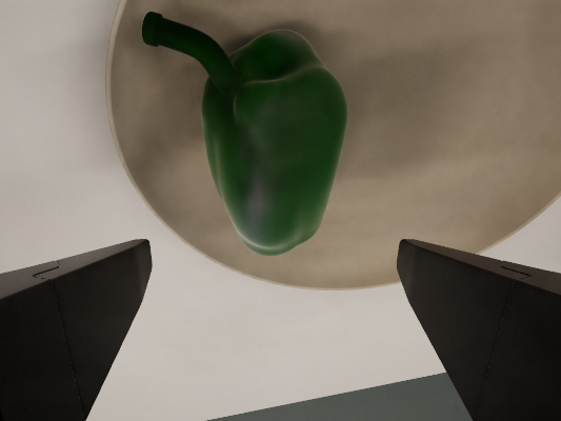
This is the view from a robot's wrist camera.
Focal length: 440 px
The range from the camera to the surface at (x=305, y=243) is 0.278 metres.
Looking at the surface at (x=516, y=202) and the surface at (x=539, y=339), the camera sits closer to the surface at (x=539, y=339).
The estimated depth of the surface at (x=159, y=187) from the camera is 0.230 metres.
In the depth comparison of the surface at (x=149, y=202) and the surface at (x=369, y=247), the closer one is the surface at (x=149, y=202).
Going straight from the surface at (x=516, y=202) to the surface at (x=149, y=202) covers 0.194 metres.
